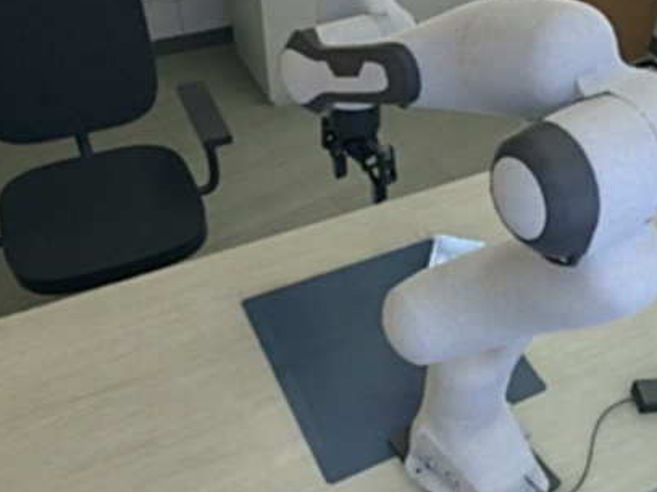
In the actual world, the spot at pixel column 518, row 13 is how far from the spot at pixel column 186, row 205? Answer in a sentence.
The spot at pixel column 186, row 205 lies at a distance from the spot at pixel column 518, row 13 of about 143.7 cm.
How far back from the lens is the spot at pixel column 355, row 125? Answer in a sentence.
In this image, the depth of the spot at pixel column 355, row 125 is roughly 102.0 cm.
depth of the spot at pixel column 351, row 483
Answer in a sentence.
The camera's distance to the spot at pixel column 351, row 483 comes out to 109.1 cm.
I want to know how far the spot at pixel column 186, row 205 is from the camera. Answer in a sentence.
In camera coordinates, the spot at pixel column 186, row 205 has a depth of 194.1 cm.
